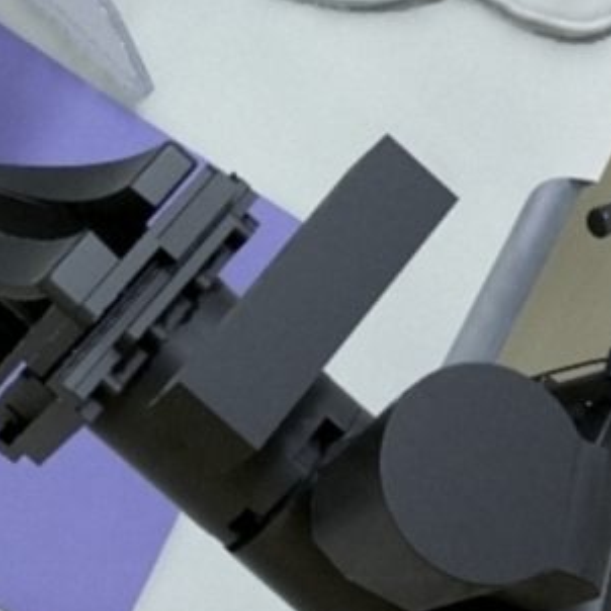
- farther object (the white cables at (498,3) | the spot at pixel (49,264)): The white cables at (498,3)
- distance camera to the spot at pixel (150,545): 109.2 cm
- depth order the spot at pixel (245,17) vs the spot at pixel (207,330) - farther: The spot at pixel (245,17)
